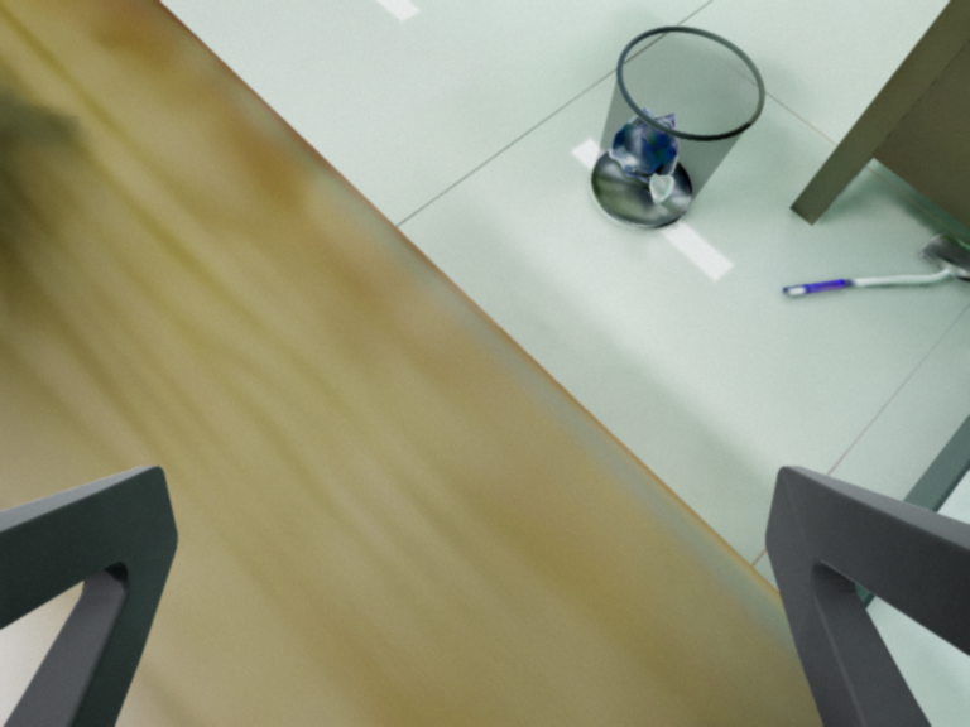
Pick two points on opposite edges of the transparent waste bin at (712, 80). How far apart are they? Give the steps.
Real size ≈ 20.9 cm
Opposite edges: (614, 87), (717, 166)
Size in pixels = √((717 - 614)² + (166 - 87)²) = 130 px
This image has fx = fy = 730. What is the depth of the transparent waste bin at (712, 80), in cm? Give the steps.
Depth = focal length · real size / size in pixels = 730 · 20.9 / 130 = 117.4 cm
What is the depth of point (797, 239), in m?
1.34
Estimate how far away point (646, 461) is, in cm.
113.3
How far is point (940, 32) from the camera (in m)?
0.99
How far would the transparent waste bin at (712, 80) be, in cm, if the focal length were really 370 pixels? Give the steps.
Depth = focal length · real size / size in pixels = 370 · 20.9 / 130 = 59.5 cm
